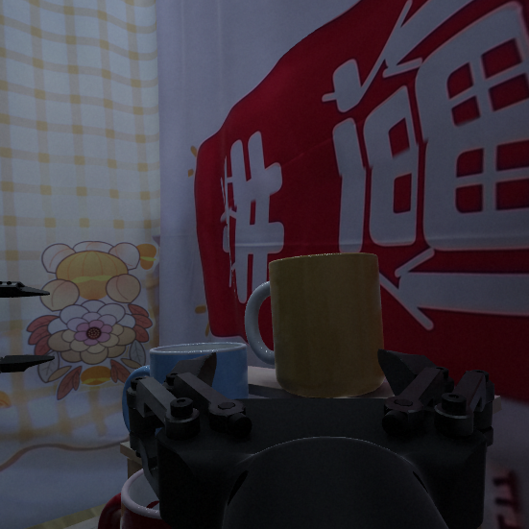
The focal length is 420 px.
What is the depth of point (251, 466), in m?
0.094
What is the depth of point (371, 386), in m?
0.291
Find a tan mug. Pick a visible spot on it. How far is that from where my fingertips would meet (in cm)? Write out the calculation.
Where the fingertips would meet: at (295, 353), depth ≈ 23.5 cm
Tan mug: at (314, 336), depth ≈ 28.7 cm
Ahead = object depth - fingertip depth = 28.7 - 23.5 = 5.2 cm
Right of the fingertips ≈ 1.8 cm
Down from the fingertips ≈ -0.2 cm
Distance = √(ahead² + right² + down²) = √(5.2² + 1.8² + (-0.2)²) = 5.5 cm
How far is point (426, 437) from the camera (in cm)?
11.5
